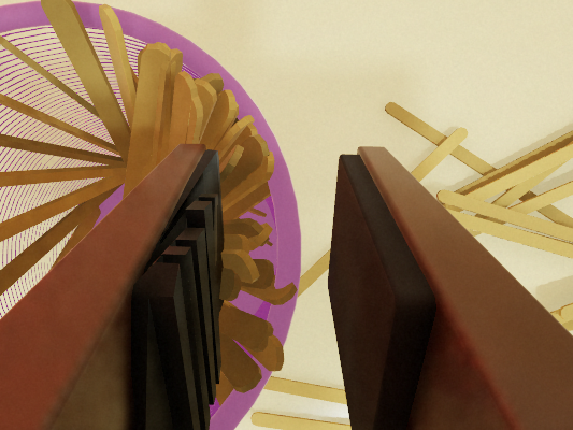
What's the z-distance of the wooden sticks near 155,110 from the camera? A rough figure will do.
=> About 3 inches
Which would the camera see as farther away: the loose tan wooden stick near 495,188 or point 4,175?
=> The loose tan wooden stick near 495,188
What distance is point 232,229 from the camera at? A rough figure will do.
=> About 3 inches
Roughly how far is the wooden sticks near 155,110 from the loose tan wooden stick near 495,188 in the actual scene? A rough figure will do.
=> About 5 inches
How far from point 313,391 is point 4,175? A rough figure will do.
=> About 5 inches
